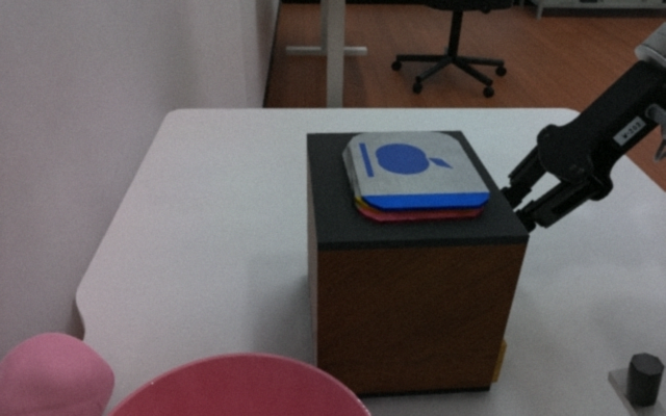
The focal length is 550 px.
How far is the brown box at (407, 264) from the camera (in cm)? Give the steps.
True size ≈ 12.7 cm
Edges: (308, 265), (522, 263)
Size in the image = √((522 - 308)² + (265 - 263)²) = 214 px
Distance from the camera = focal length × true size / size in the image = 550 × 12.7 / 214 = 32.6 cm
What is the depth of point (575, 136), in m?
0.408
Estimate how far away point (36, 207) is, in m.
0.402
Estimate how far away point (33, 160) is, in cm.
39.8
